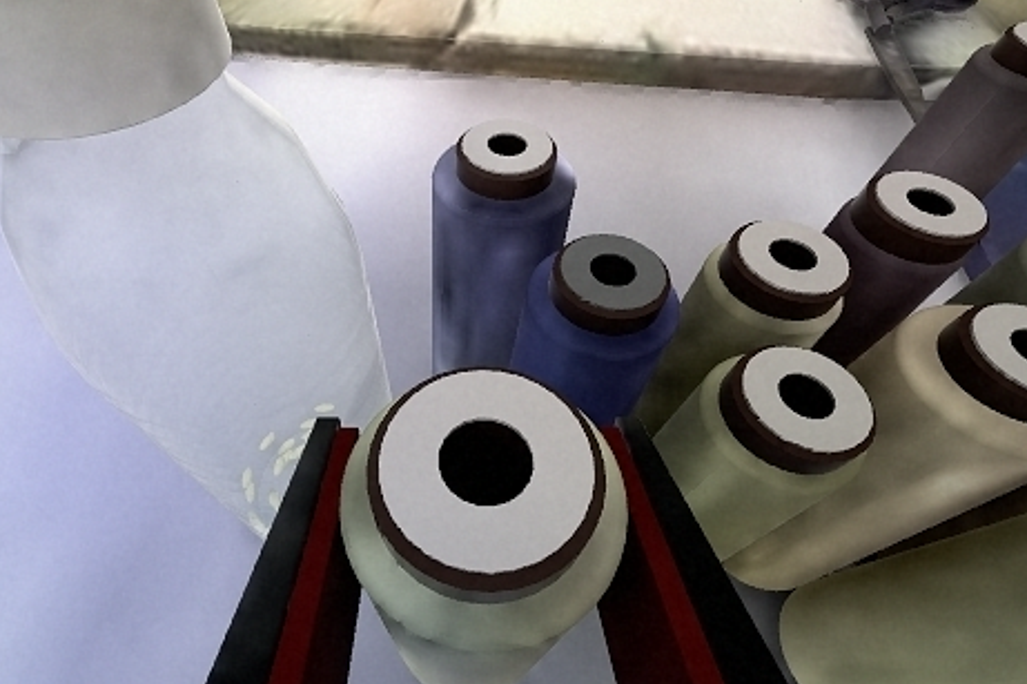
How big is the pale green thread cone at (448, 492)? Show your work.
True size ~ 3.4 cm
Opposite edges: (374, 416), (575, 623)
Size in pixels = sqrt((575 - 374)**2 + (623 - 416)**2) = 289 px
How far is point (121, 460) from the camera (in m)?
0.225
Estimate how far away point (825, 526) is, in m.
0.145
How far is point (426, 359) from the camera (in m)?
0.254
